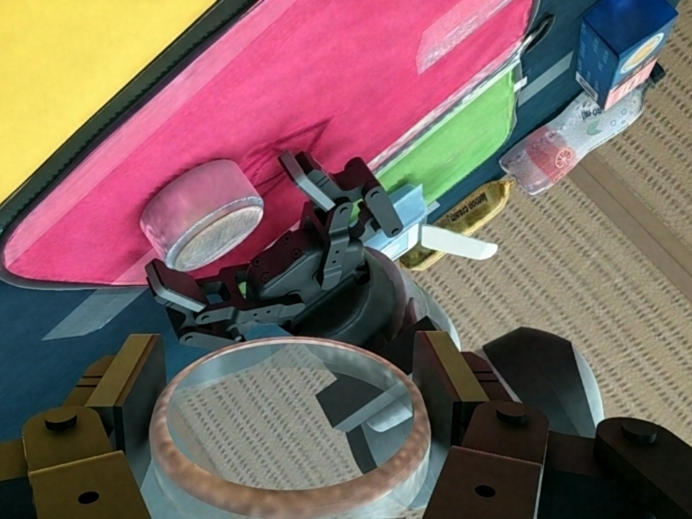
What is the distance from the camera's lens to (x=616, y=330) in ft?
4.23

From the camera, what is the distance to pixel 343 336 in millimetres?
428

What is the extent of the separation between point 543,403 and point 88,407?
0.39 metres

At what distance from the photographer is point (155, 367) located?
14.2cm

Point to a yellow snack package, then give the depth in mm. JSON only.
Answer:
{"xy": [464, 222], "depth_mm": 967}

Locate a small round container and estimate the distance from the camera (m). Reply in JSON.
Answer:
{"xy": [193, 228], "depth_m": 0.306}

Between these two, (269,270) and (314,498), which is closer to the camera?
(314,498)

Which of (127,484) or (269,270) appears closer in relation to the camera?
(127,484)

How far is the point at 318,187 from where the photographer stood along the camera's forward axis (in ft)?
1.14

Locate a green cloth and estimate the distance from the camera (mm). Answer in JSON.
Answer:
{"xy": [460, 150], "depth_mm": 659}

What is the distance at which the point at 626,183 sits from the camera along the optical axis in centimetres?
132.5

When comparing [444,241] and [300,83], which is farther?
[444,241]

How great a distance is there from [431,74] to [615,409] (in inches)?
40.80

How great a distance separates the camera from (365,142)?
449mm

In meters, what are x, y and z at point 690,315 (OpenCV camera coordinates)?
(0.632, 0.103, 1.276)

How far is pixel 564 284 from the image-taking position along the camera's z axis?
131.3 centimetres

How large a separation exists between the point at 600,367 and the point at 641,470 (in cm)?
127.1

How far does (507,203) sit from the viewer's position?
1.35m

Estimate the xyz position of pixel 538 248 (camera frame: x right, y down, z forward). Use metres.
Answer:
(0.373, -0.022, 1.329)

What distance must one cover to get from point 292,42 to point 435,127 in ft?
0.88
